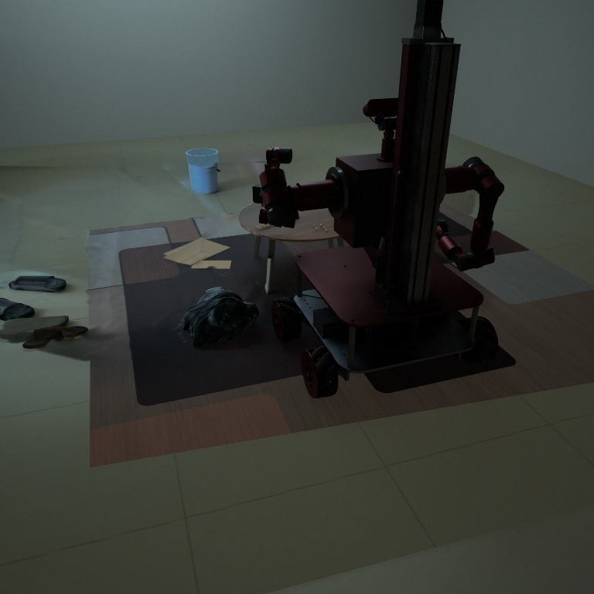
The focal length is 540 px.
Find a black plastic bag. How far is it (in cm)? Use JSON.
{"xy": [212, 308], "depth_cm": 222.8}
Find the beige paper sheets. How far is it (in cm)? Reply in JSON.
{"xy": [199, 250], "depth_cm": 305.3}
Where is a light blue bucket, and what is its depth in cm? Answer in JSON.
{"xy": [202, 162], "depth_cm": 379.3}
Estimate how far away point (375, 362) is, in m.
1.858
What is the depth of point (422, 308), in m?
1.797
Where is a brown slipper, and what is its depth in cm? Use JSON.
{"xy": [66, 334], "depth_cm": 227.1}
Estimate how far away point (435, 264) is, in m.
2.124
